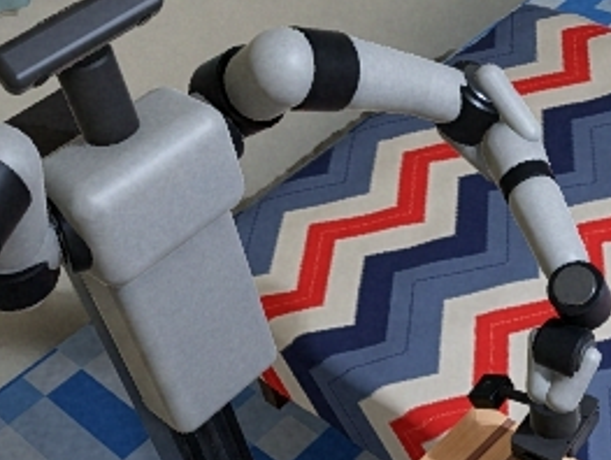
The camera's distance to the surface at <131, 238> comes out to 1.09 meters.
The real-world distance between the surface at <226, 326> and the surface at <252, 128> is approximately 0.26 meters.
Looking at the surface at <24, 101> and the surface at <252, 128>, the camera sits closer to the surface at <252, 128>.
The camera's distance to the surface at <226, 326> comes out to 1.29 meters.
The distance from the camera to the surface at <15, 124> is 1.24 meters.
